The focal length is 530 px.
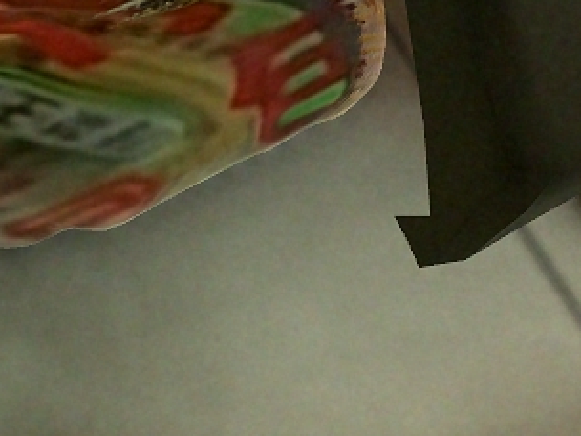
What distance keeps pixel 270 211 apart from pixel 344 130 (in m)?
0.042

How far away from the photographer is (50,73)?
142mm

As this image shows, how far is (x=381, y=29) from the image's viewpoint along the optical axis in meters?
0.175

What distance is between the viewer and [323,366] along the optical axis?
0.172 m

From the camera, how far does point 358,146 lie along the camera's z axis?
20.9 centimetres

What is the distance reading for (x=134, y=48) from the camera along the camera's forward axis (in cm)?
14.8

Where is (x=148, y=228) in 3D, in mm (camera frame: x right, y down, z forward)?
(-53, 4, 189)

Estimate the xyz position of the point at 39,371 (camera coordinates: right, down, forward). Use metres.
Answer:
(-0.085, 0.052, 0.161)

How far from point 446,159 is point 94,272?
178 millimetres

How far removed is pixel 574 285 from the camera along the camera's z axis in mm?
190

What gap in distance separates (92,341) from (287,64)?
0.349ft

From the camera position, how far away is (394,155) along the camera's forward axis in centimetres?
20.8

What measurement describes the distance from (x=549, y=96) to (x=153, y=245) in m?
0.177

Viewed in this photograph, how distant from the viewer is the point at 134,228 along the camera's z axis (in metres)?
0.188

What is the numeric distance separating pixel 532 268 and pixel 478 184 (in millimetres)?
186

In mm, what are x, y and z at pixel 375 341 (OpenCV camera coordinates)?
(23, 39, 177)

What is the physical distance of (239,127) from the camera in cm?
16.0
